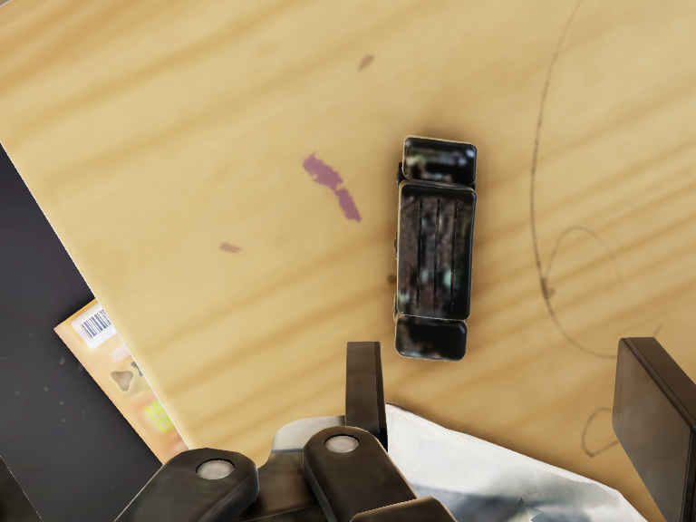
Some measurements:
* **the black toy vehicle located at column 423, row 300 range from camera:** 24 centimetres
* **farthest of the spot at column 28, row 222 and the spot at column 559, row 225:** the spot at column 28, row 222
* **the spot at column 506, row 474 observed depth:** 27 centimetres
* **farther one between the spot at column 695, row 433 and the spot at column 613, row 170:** the spot at column 613, row 170
